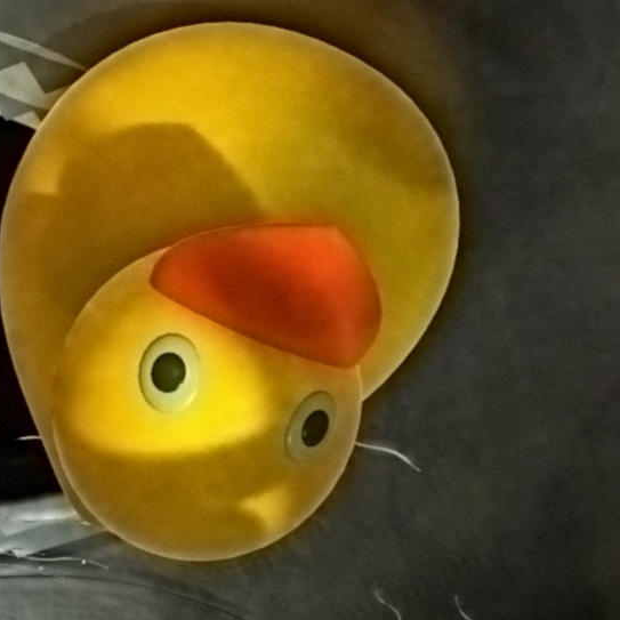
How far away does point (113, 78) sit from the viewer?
147 millimetres

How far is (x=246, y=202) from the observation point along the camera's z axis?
0.482 feet

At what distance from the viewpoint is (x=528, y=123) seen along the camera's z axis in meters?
0.169

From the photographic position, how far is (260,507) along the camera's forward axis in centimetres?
12.8

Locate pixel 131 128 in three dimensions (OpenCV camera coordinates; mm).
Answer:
(-22, -23, 146)

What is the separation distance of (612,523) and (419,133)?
10.5 cm

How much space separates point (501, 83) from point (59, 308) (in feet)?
0.229

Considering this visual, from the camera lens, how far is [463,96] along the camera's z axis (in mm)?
167

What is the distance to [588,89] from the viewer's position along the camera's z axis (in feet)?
0.540

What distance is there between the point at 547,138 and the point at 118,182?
0.212ft

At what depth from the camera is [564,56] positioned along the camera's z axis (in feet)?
0.529

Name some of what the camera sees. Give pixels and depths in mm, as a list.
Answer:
- yellow rubber duck (247, 266): 121 mm

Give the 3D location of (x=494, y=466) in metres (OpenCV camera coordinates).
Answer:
(0.034, 0.028, 0.215)

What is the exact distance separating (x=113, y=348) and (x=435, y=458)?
0.101 meters

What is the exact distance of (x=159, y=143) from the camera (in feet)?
0.476
